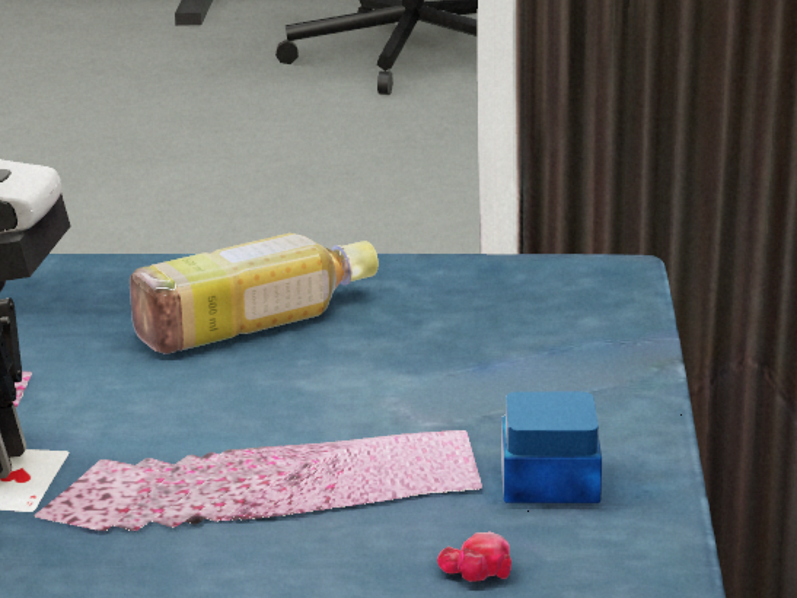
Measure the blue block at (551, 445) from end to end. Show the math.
Physical size ≈ 7.6 cm
Opposite edges: (551, 392), (551, 503)
Size in the image = 503 - 392 = 111 px
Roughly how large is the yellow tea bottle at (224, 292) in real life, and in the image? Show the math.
Physical size ≈ 18.6 cm
Opposite edges: (131, 316), (350, 261)
Size in the image = √((350 - 131)² + (316 - 261)²) = 226 px
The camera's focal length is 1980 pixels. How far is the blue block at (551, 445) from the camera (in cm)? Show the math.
Distance = focal length × physical size / size in the image = 1980 × 7.6 / 111 = 135.6 cm
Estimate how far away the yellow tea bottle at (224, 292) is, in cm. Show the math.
Distance = focal length × physical size / size in the image = 1980 × 18.6 / 226 = 163.0 cm
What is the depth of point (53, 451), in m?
1.39
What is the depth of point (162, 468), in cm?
135.8
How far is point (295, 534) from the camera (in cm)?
127.2
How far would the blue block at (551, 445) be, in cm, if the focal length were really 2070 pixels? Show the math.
Distance = focal length × physical size / size in the image = 2070 × 7.6 / 111 = 141.7 cm
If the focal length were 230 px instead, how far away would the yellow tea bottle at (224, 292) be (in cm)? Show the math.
Distance = focal length × physical size / size in the image = 230 × 18.6 / 226 = 18.9 cm
